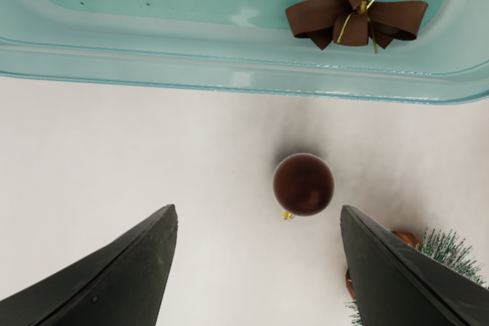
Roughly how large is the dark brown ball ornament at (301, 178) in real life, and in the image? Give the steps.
Actual size ≈ 4.7 cm
Edge pixels: (293, 154), (313, 215)
Apparent size = √((313 - 293)² + (215 - 154)²) = 64 px
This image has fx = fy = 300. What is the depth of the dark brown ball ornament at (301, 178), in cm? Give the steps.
Depth = focal length · actual size / apparent size = 300 · 4.7 / 64 = 22.0 cm
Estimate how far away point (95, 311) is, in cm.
6.5
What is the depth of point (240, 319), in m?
0.299
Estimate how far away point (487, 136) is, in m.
0.271
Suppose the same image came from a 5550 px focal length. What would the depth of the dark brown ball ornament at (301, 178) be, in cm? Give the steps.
Depth = focal length · actual size / apparent size = 5550 · 4.7 / 64 = 407.6 cm
